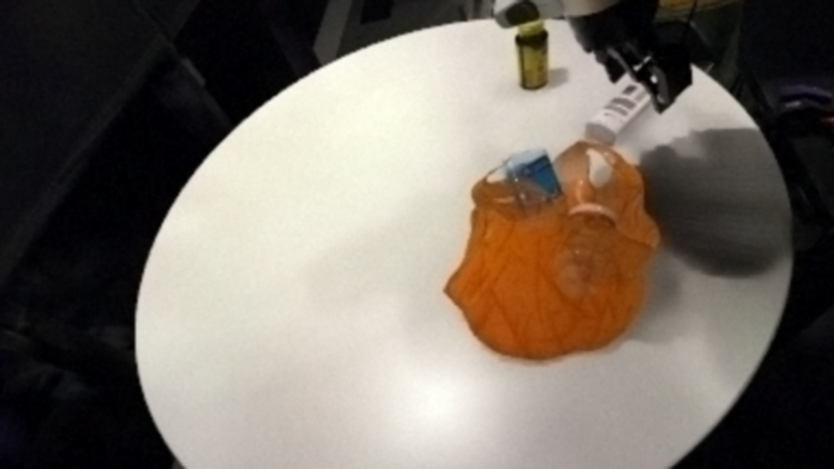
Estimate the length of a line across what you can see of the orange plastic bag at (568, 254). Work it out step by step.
Physical size: about 18.3 cm
Endpoints: (471, 227), (643, 275)
Size in pixels = sqrt((643 - 471)^2 + (275 - 227)^2) = 179 px
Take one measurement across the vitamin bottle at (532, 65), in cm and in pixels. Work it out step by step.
Physical size: about 8.6 cm
Endpoints: (531, 35), (534, 91)
Size in pixels = sqrt((534 - 531)^2 + (91 - 35)^2) = 56 px
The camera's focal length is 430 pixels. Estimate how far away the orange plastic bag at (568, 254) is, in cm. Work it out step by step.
Distance from the camera = focal length * physical size / size in pixels = 430 * 18.3 / 179 = 44.0 cm
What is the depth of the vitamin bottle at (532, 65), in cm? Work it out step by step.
Distance from the camera = focal length * physical size / size in pixels = 430 * 8.6 / 56 = 66.0 cm
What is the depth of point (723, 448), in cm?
121.4
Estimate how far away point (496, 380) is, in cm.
43.7
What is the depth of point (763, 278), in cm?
43.1
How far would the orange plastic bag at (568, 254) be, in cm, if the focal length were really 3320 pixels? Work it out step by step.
Distance from the camera = focal length * physical size / size in pixels = 3320 * 18.3 / 179 = 339.4 cm
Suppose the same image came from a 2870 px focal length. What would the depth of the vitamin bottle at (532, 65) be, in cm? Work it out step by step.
Distance from the camera = focal length * physical size / size in pixels = 2870 * 8.6 / 56 = 440.8 cm
